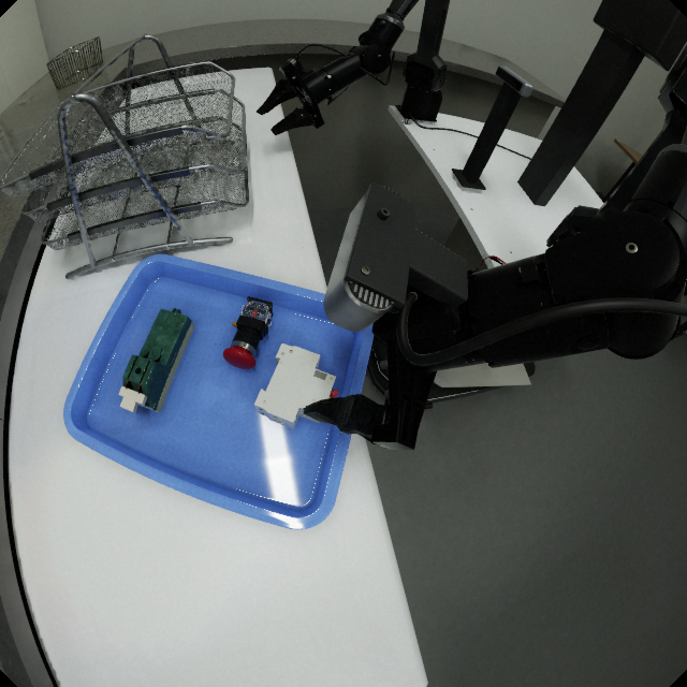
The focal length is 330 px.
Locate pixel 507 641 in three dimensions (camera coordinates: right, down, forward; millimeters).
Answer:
(657, 1195, 799)

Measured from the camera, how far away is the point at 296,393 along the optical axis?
0.315 m

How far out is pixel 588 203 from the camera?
69.5 centimetres

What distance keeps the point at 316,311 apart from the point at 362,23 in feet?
5.544

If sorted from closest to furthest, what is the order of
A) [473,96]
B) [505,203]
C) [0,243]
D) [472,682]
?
1. [0,243]
2. [505,203]
3. [472,682]
4. [473,96]

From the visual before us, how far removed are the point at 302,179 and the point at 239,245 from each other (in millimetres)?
1128

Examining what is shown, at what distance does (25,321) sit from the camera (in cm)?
33.1

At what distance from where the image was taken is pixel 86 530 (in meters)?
0.244

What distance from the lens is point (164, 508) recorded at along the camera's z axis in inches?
10.94

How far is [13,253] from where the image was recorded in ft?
0.964

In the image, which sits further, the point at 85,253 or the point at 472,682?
the point at 472,682

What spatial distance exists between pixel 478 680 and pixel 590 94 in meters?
1.837

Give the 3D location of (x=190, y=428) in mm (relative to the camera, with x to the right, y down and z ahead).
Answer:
(-165, 92, 317)

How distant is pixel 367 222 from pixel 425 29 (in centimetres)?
72.9

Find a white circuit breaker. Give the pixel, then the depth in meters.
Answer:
[296,374], 0.323 meters

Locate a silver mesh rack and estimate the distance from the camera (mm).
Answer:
(128,152), 252 mm

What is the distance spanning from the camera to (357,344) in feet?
1.206

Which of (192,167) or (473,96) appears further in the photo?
(473,96)

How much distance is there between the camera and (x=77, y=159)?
234mm
